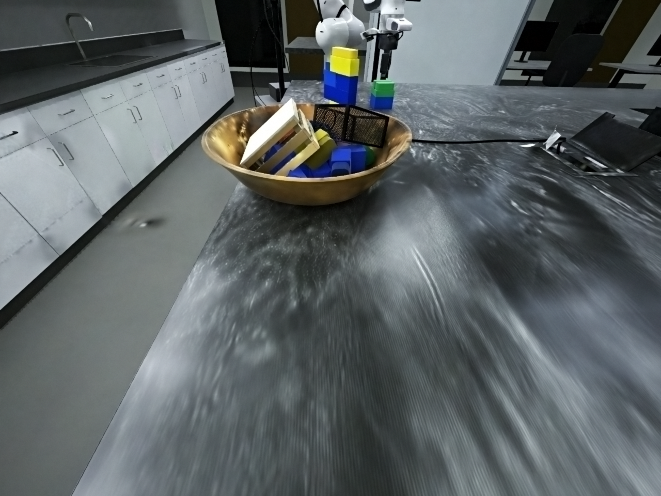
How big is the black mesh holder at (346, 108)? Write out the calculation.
Physical size: about 14.6 cm
Edges: (313, 117), (386, 130)
Size in the image = sqrt((386 - 313)^2 + (130 - 117)^2) = 74 px
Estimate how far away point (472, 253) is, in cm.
36.2
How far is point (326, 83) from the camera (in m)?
0.81
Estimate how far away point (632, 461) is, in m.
0.20
